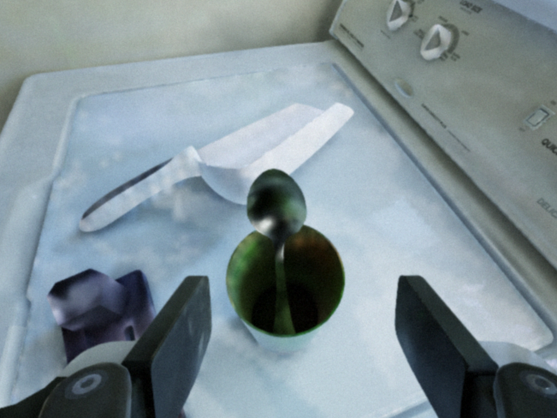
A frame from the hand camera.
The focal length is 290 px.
Prompt: How far away from the viewer does the scoop at <312, 129> sit? (Unit: cm)
Response: 30.3 centimeters.

Prompt: Estimate the extra distance from the camera to the knob at <395, 19> compared with the surface at <124, 296>. (Unit: cm)
Response: 15.5 centimeters.

Prompt: the depth at the metal spoon at <279, 206>? (Unit: cm)
Response: 18.3 centimeters.

Prompt: How far off is the surface at <536, 108> from whoever took this picture? (Unit: cm)
Response: 27.0 centimeters.

